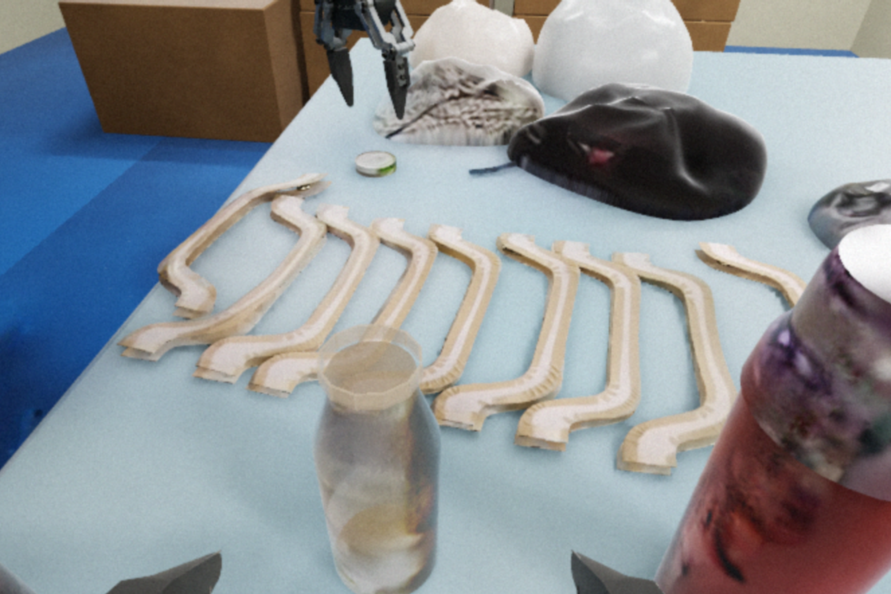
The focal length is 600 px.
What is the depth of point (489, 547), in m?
0.366
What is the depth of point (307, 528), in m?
0.375
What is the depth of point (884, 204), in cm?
59.9
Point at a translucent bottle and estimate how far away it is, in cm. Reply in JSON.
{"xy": [371, 465], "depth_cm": 26.7}
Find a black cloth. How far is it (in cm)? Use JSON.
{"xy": [645, 129], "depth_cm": 69.9}
